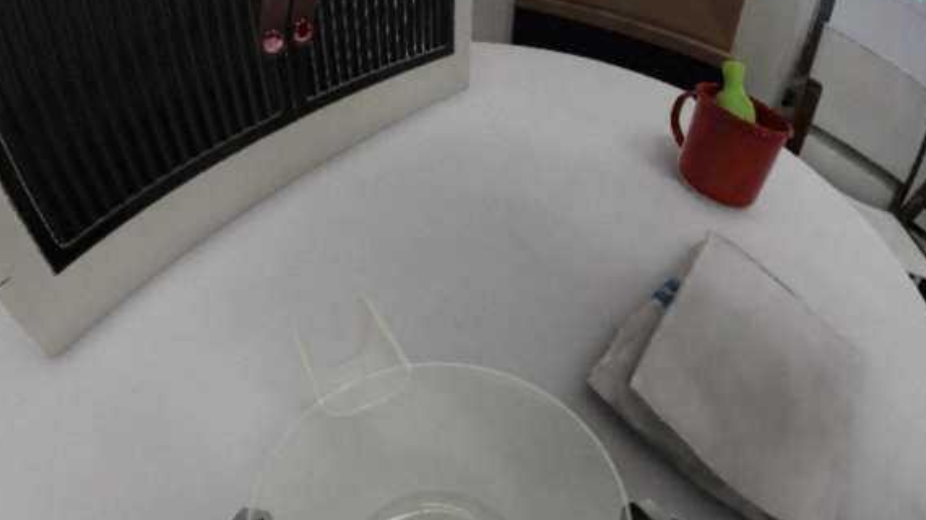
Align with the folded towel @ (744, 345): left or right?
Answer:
right
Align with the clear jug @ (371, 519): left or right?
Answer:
left
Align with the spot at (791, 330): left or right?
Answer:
right
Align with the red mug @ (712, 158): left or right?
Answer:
right
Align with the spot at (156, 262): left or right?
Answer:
left
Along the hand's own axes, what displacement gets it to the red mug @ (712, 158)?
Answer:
right 8.6 inches, up 6.4 inches, forward 7.4 inches
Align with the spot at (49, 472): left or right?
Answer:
left
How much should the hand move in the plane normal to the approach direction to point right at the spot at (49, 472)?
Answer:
left 8.0 inches, down 1.3 inches
